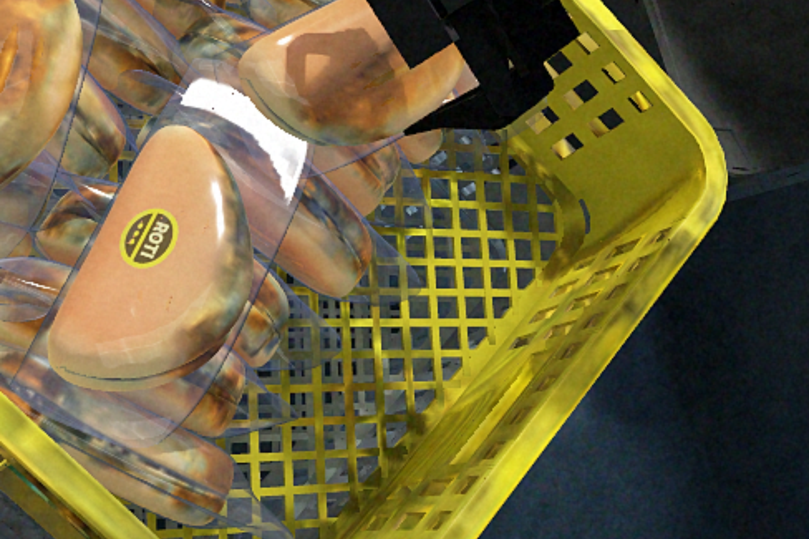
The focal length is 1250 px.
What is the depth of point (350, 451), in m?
0.78
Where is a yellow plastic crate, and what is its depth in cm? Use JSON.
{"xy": [481, 422], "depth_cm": 75.0}
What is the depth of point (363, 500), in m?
0.77
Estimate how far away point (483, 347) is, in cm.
83.6
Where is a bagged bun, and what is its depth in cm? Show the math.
Position in the image: (196, 229)
Edge pixels: (83, 432), (245, 141)
Size in pixels = √((245 - 83)² + (432 - 141)²) = 333 px
Actual size ≈ 17.1 cm
Distance from the camera = focal length · actual size / size in pixels = 1250 · 17.1 / 333 = 64.2 cm
